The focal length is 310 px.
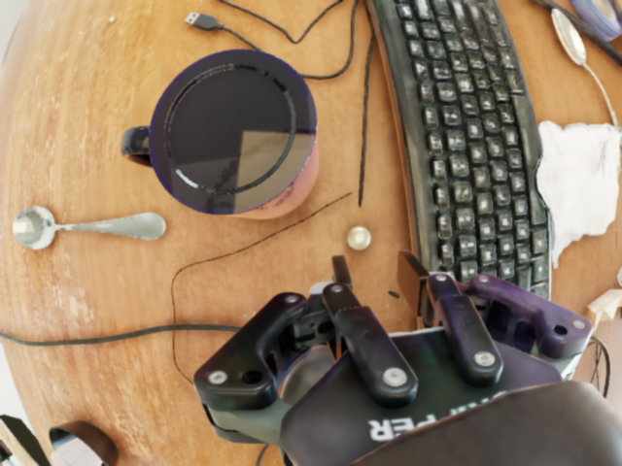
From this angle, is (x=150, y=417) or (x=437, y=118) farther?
(x=150, y=417)

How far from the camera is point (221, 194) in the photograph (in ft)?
0.418

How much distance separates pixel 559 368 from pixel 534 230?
173 mm

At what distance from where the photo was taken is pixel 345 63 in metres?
0.219

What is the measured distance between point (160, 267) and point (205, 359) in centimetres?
8.5

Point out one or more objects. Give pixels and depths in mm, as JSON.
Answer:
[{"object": "spoon", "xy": [574, 40], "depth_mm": 203}, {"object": "small shiny ball", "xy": [356, 240], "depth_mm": 215}, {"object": "white napkin", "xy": [594, 152], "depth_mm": 181}, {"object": "long black cable", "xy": [65, 342], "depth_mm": 222}, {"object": "metal utensil", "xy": [39, 234], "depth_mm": 227}, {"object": "dark blue mug", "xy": [207, 159], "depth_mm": 129}]

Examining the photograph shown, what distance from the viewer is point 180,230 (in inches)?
8.93

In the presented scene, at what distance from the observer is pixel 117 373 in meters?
0.234

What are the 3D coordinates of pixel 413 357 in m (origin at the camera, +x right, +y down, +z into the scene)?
(0.030, 0.037, 0.081)

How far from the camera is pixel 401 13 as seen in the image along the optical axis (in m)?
0.190

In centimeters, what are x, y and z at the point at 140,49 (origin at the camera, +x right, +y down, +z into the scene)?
(-16.2, -17.5, 22.2)

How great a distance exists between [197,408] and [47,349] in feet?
0.648

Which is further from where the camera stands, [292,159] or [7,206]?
[7,206]

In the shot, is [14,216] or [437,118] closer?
[437,118]

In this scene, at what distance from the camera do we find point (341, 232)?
0.224 m

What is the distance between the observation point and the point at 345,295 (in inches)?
4.60

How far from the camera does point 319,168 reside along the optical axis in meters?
0.223

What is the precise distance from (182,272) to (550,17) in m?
0.469
